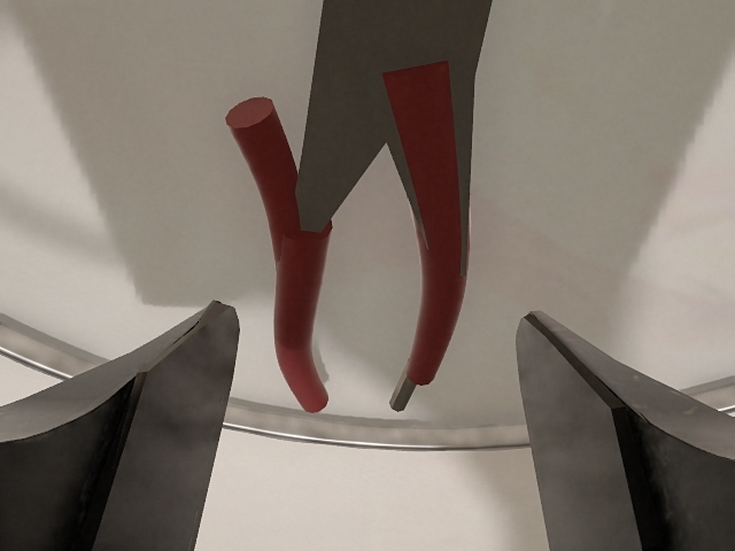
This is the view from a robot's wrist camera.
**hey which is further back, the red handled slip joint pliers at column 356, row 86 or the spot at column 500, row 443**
the spot at column 500, row 443

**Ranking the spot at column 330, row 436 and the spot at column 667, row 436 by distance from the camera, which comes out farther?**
the spot at column 330, row 436

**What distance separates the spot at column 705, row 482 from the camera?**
about 6.9 cm

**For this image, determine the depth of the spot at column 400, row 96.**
about 10.4 cm

